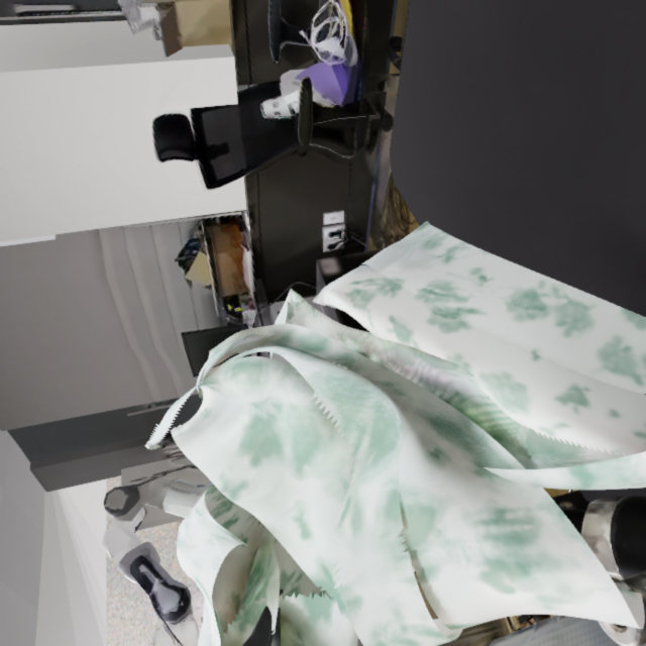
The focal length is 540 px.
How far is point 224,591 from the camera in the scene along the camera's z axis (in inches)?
7.46

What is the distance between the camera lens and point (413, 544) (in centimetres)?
13.1

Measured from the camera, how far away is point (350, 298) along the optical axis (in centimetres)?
20.1

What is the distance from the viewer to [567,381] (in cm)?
16.6

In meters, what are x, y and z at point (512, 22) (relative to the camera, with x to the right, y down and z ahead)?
(0.162, -0.257, 0.466)

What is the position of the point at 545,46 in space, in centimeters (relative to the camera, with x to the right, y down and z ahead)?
(17.6, -21.8, 43.0)

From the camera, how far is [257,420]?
0.160 metres

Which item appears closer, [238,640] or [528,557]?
[528,557]

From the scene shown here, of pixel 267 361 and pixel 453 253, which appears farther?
pixel 453 253

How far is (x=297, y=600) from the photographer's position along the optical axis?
17.0cm

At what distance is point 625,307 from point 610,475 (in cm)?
31.0

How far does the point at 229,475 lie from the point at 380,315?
7.5 centimetres

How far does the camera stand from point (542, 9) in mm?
426

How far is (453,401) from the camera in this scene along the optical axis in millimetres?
167

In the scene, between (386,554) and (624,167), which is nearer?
(386,554)

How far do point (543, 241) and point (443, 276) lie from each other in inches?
11.79
